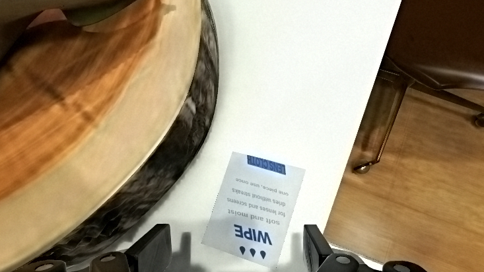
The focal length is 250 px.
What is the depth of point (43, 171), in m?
0.133
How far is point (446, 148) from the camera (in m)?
0.969
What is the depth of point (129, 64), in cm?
14.8
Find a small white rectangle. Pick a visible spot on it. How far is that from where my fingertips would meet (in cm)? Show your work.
Where the fingertips would meet: pixel (238, 237), depth ≈ 14.8 cm
Small white rectangle: pixel (261, 203), depth ≈ 19.2 cm
Ahead = object depth − fingertip depth = 19.2 − 14.8 = 4.4 cm
Right of the fingertips ≈ 1.3 cm
Down from the fingertips ≈ -1.3 cm
Total distance = √(ahead² + right² + down²) = √(4.4² + 1.3² + (-1.3)²) = 4.8 cm
